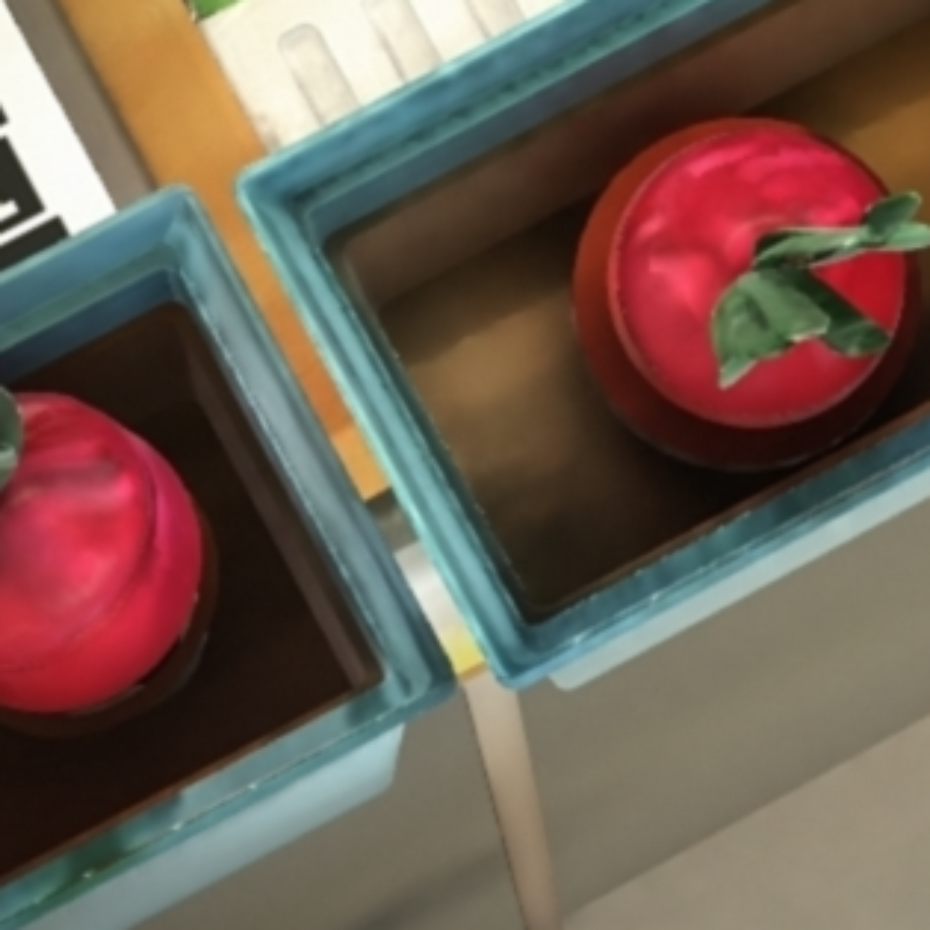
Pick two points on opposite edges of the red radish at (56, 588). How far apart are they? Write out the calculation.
Real span: about 5.2 cm
Endpoints: (56, 393), (56, 711)
Span in pixels = 711 - 393 = 318 px
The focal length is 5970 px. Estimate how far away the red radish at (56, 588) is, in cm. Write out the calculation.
Distance = focal length * real span / span in pixels = 5970 * 5.2 / 318 = 97.6 cm
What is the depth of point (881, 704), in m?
1.614
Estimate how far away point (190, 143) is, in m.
1.160
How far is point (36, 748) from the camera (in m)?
1.026
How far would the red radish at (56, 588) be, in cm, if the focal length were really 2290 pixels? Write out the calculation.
Distance = focal length * real span / span in pixels = 2290 * 5.2 / 318 = 37.4 cm
